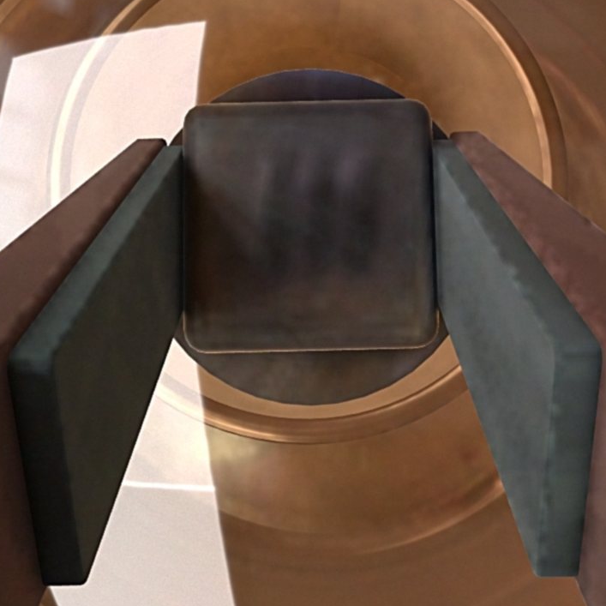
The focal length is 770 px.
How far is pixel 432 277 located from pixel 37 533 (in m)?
0.06

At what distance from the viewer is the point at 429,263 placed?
0.327 feet

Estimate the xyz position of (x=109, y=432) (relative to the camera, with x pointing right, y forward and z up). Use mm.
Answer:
(-16, 67, -11)

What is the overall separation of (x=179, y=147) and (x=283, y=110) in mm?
15

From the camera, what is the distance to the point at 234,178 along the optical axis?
0.325ft

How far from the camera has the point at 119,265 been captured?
0.07m

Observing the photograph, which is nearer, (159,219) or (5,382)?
(5,382)

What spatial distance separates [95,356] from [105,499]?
12 mm

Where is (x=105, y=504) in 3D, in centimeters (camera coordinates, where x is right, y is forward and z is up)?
(-1.6, 6.6, -1.6)

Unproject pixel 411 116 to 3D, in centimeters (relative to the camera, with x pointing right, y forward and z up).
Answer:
(1.4, 9.9, 2.4)

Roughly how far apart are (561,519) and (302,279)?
0.162 ft

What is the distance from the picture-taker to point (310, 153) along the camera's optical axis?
99mm

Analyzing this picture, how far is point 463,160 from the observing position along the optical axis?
94 millimetres

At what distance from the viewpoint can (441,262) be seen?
0.10m

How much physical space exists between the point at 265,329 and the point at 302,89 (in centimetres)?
4.3

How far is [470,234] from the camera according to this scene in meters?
0.08

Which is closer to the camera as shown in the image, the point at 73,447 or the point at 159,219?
the point at 73,447

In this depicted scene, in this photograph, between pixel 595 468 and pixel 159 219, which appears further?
pixel 159 219

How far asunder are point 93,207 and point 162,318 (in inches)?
0.65

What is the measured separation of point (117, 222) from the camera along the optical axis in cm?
7.6

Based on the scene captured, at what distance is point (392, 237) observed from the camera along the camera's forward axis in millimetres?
99
